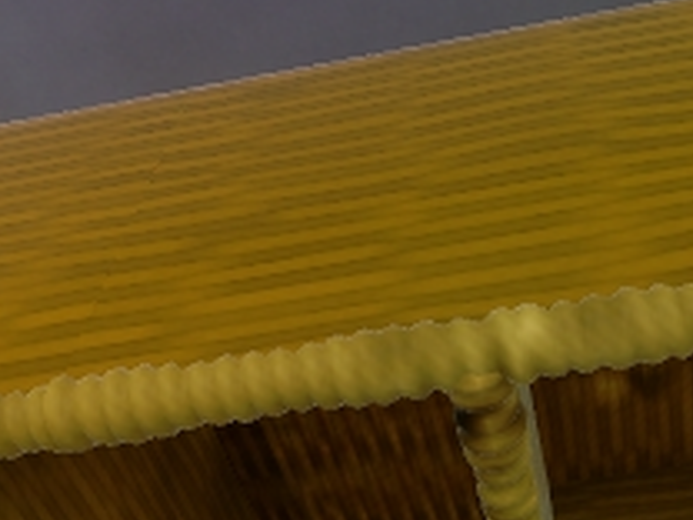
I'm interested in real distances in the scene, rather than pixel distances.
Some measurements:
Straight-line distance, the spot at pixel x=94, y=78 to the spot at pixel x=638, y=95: 32.7cm.
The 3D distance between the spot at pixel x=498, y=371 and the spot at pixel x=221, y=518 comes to 12.3cm.
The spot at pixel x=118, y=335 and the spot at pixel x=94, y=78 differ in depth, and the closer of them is the spot at pixel x=118, y=335.
